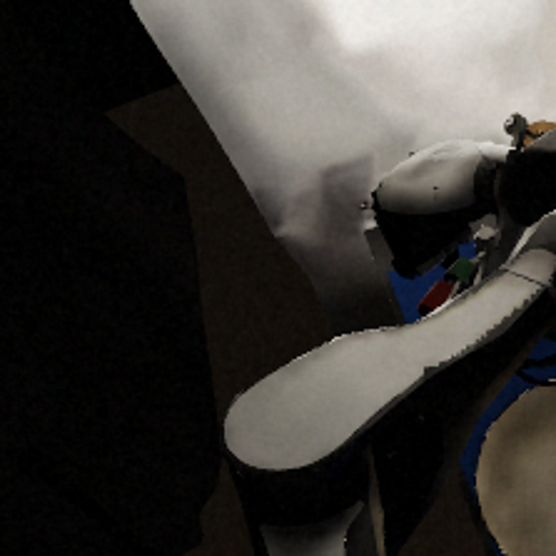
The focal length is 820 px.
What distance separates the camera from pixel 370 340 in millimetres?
371

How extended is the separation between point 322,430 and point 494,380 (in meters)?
0.11

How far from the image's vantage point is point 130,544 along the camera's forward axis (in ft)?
4.02

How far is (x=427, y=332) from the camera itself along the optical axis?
38.7 cm

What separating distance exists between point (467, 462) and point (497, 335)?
35.1cm

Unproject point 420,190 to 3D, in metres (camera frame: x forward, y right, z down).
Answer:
(0.595, 0.105, -0.063)

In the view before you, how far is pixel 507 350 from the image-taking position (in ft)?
1.28

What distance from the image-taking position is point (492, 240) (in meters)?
0.57

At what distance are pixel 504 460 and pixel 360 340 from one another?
0.38m

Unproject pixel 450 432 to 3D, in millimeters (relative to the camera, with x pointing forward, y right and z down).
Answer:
(368, 80, 71)

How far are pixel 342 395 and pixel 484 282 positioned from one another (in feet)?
0.43

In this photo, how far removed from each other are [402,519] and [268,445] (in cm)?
10.3

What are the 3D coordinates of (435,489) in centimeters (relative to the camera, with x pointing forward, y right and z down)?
(37.8, 7.5, 10.0)

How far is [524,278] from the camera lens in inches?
16.60

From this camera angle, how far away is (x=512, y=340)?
39.4 cm

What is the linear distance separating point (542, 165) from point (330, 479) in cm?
29.1

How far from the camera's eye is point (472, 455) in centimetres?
70.7

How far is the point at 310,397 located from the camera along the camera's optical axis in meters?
0.34
